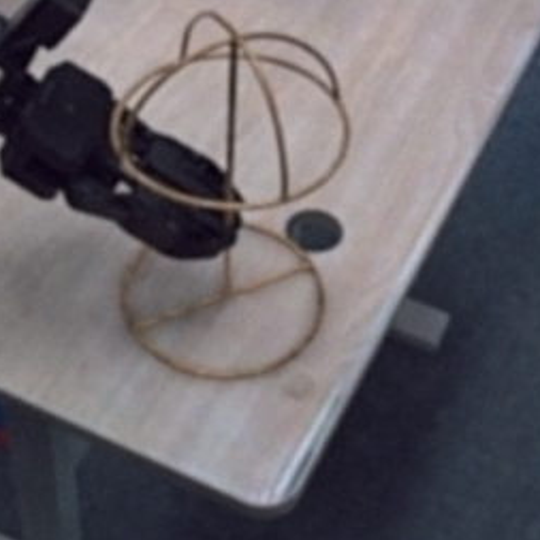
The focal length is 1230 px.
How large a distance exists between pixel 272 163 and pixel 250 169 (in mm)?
20

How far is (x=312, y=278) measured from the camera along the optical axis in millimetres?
972

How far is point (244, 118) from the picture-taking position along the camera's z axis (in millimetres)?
1087

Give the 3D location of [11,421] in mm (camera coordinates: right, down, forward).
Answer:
(-237, 139, 1138)

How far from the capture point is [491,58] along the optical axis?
3.821 ft

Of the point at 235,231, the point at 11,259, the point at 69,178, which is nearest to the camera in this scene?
the point at 69,178

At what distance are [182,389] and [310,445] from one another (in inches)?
4.02

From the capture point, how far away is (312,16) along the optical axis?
118.9 cm

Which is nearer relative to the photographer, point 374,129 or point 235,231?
point 235,231

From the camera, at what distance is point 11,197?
39.66 inches

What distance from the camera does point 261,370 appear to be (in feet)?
2.97

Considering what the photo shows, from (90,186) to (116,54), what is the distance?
32.2 cm

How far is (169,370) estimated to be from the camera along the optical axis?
0.91 metres

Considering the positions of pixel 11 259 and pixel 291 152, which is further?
pixel 291 152

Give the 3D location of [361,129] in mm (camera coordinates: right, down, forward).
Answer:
(82, -126, 1088)

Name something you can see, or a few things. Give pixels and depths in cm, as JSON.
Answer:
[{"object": "gold wire stand", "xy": [161, 80], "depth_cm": 76.0}]

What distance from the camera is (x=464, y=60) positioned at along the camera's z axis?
1160 mm

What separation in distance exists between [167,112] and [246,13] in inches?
6.35
